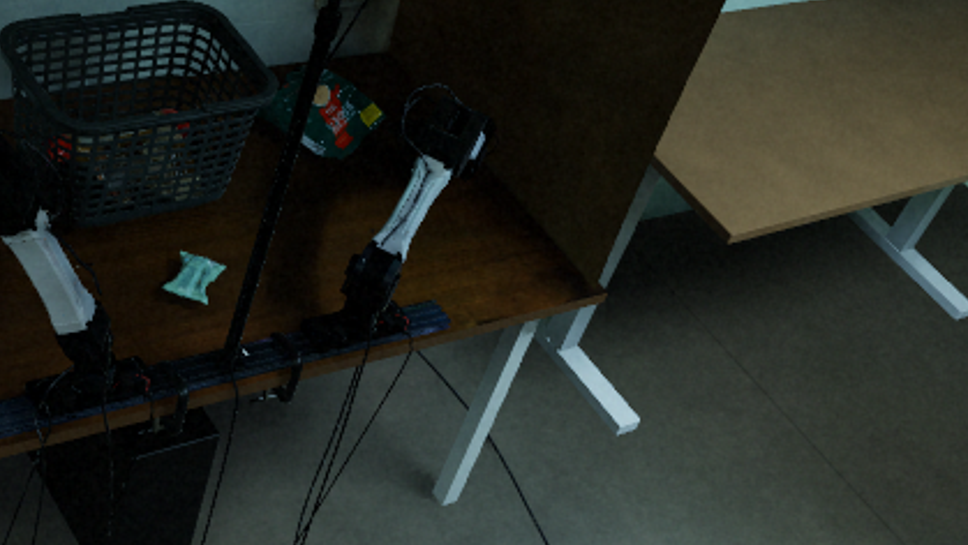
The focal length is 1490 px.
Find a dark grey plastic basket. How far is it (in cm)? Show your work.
Location: (93, 197)
Opposite edges: (127, 6), (165, 211)
Apparent size = √((165 - 127)² + (211 - 6)²) = 208 px
Actual size ≈ 36.7 cm
Depth = focal length × actual size / apparent size = 1490 × 36.7 / 208 = 262.9 cm
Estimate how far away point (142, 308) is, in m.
2.57
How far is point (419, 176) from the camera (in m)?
2.59
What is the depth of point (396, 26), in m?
3.25
